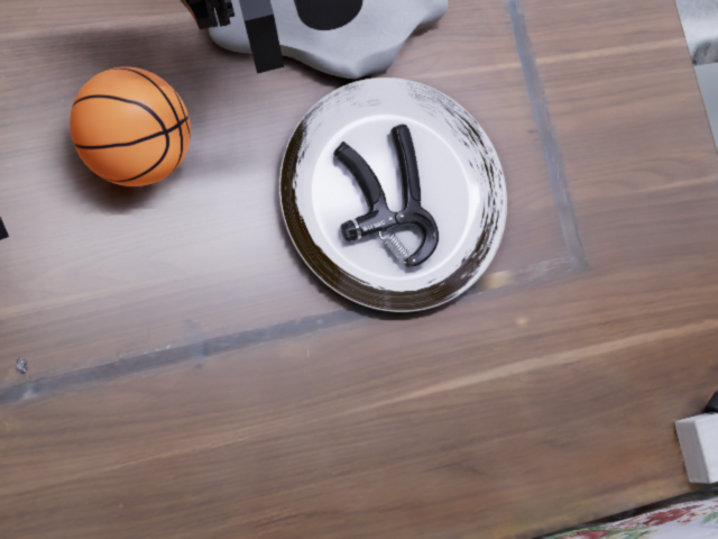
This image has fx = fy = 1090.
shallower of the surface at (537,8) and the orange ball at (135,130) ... The orange ball at (135,130)
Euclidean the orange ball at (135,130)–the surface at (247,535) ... 41.3 centimeters
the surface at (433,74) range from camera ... 124.0 centimeters
